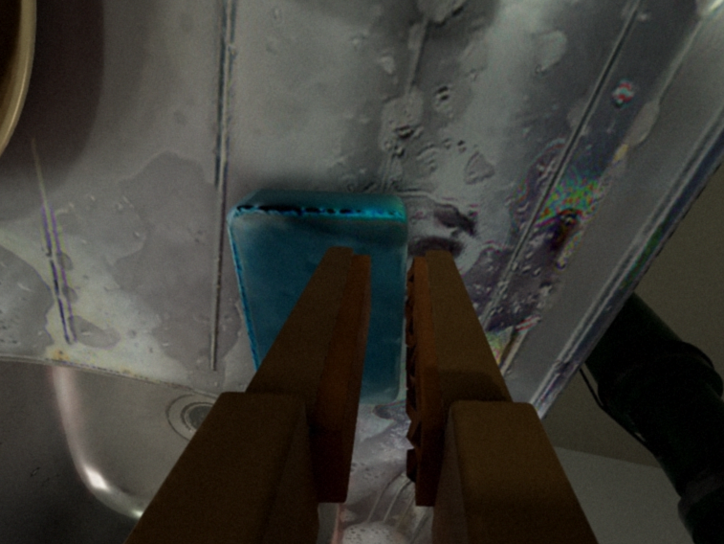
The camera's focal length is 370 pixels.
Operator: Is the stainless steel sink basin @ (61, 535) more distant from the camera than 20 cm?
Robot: Yes.
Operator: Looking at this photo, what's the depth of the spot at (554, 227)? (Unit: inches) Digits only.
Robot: 6.5
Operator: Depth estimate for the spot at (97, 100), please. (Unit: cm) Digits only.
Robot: 16.2
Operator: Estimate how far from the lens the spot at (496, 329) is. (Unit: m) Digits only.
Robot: 0.196
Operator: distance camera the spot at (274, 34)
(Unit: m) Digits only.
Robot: 0.141
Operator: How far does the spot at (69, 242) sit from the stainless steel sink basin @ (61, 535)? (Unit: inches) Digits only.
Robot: 18.0
